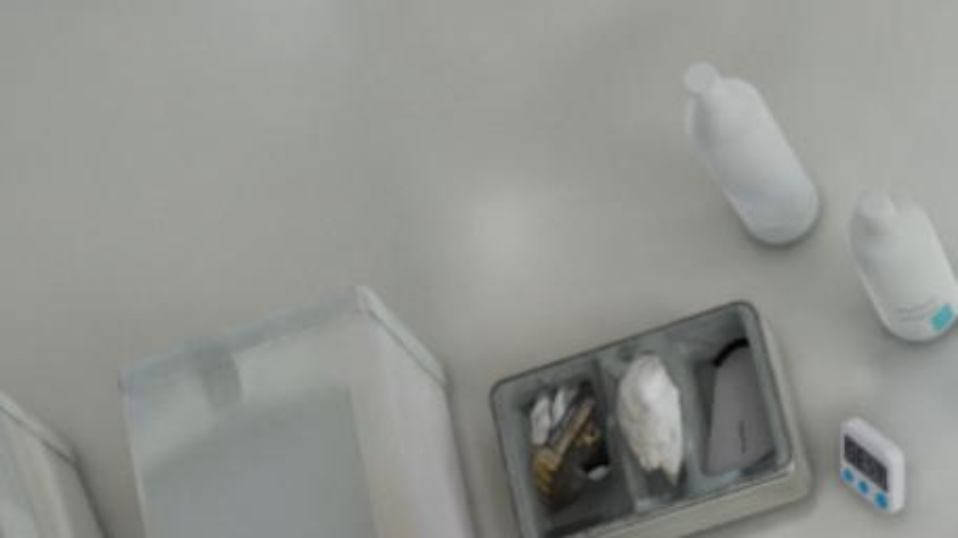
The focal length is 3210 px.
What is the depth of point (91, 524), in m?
2.628
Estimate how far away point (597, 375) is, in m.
2.465
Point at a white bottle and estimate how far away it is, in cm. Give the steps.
Position in the image: (740, 148)
Edge pixels: (711, 172), (780, 130)
Span in pixels = sqrt((780 - 711)^2 + (172 - 130)^2) = 81 px
Real span: about 6.0 cm
Distance = focal length * real span / span in pixels = 3210 * 6.0 / 81 = 237.8 cm
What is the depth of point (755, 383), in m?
2.442
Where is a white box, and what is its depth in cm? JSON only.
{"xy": [351, 513], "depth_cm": 236.5}
